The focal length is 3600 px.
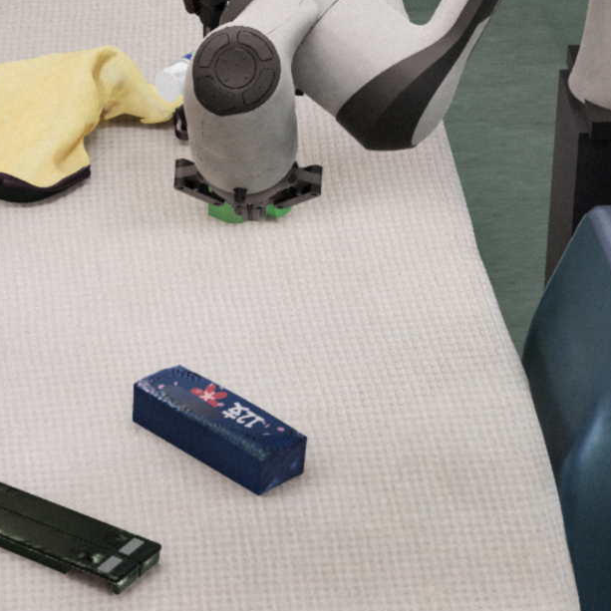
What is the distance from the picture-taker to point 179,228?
3.49m

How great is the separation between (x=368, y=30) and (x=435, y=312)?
0.60m

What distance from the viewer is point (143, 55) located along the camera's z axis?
3799mm

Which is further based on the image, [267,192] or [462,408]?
[462,408]

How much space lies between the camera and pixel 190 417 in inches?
123.42

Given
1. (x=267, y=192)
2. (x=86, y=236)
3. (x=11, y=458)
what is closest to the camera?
(x=267, y=192)

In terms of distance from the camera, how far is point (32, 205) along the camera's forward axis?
3.52 metres

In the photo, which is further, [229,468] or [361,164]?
[361,164]

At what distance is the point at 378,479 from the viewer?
3126 mm

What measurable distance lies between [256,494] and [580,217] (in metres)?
0.76

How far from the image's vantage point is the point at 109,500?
10.142ft

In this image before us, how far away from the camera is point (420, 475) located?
10.277 feet

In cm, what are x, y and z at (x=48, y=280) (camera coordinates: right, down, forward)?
(-24.3, -2.4, 340.0)

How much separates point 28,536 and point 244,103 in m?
0.47

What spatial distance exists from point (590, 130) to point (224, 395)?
26.47 inches

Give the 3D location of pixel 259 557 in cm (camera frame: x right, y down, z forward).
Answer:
(-3.9, 21.2, 302.5)

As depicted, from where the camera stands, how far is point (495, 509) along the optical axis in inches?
121.72

